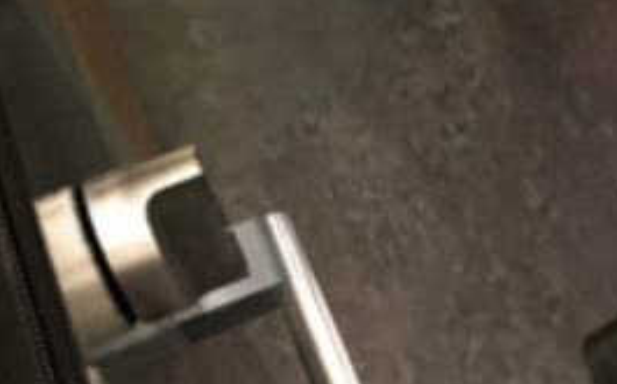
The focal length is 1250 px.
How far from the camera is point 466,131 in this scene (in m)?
1.064

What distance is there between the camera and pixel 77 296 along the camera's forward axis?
0.242m

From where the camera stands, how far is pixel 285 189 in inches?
41.98

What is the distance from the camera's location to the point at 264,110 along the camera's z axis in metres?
1.104

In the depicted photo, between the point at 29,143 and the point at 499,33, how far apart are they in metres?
0.882

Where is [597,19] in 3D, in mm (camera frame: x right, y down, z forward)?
(255, -152, 1094)

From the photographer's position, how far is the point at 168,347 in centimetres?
33.9

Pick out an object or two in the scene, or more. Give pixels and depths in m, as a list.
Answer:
- oven knob [175,264]: 0.299 m

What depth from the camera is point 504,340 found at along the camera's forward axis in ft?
3.206

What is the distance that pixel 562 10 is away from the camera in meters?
1.103

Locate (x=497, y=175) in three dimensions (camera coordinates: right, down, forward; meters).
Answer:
(0.158, -0.014, 1.042)

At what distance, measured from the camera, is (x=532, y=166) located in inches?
40.96
